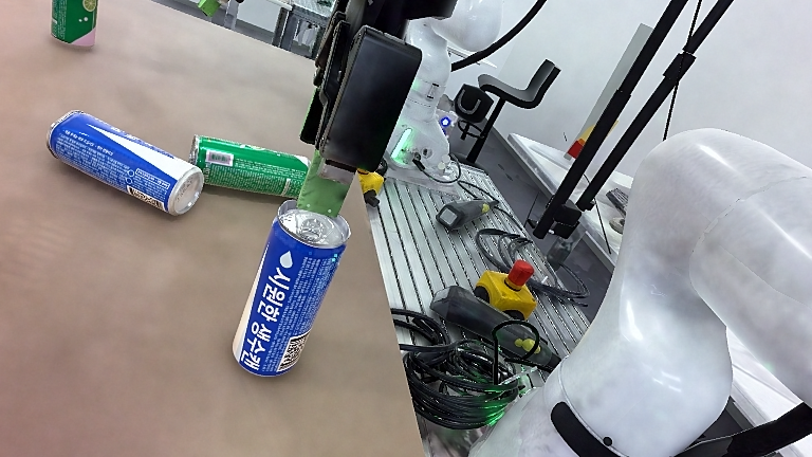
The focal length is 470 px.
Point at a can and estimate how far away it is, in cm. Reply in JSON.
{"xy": [263, 347], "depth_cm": 33.9}
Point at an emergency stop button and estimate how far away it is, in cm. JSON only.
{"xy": [508, 300], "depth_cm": 74.0}
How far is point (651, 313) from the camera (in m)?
0.358
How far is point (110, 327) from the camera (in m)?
0.341
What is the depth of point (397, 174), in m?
1.075
